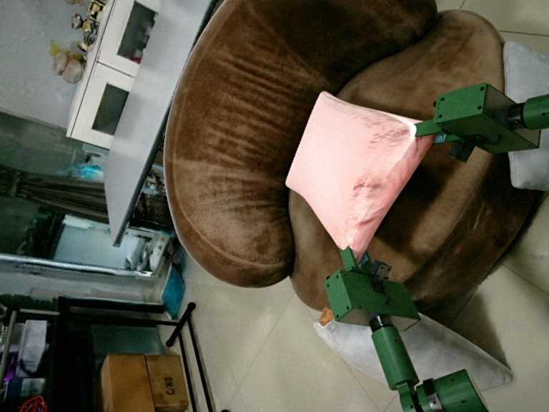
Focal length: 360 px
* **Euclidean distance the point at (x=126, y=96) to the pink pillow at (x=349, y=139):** 58 inches
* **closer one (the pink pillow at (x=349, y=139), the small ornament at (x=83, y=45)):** The pink pillow
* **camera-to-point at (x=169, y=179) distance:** 42 inches
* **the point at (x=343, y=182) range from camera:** 27 inches
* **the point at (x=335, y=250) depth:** 35 inches
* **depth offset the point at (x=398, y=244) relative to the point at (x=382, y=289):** 6 inches
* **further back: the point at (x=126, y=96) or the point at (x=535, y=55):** The point at (x=126, y=96)
